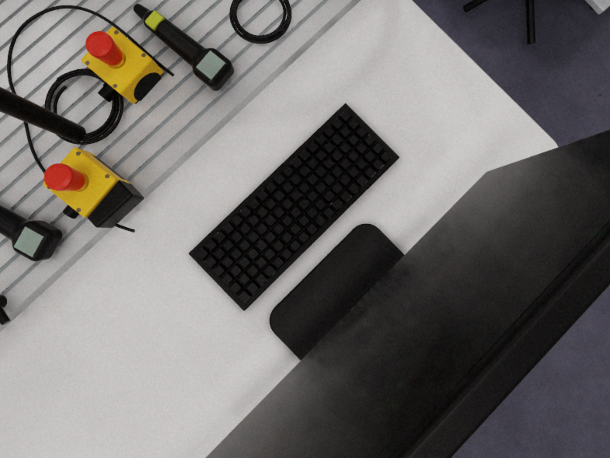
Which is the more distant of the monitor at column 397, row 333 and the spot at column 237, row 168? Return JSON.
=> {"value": "spot at column 237, row 168"}
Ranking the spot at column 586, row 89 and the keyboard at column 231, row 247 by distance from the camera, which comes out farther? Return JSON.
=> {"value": "spot at column 586, row 89"}
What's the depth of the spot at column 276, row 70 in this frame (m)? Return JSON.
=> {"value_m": 0.614}
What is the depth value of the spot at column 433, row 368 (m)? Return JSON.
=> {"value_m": 0.233}
